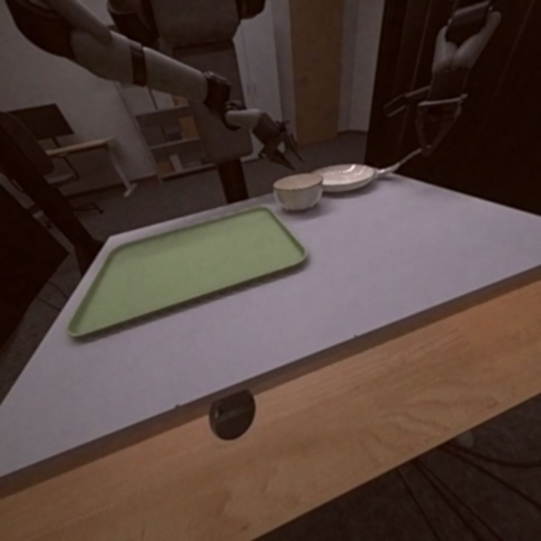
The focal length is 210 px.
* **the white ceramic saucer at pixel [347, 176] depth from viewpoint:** 23.6 inches
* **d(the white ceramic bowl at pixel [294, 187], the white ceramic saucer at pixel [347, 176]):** 7.3 inches
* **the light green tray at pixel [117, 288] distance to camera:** 14.4 inches
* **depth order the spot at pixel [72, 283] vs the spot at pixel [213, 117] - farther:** the spot at pixel [72, 283]
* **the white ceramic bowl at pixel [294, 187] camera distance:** 21.1 inches
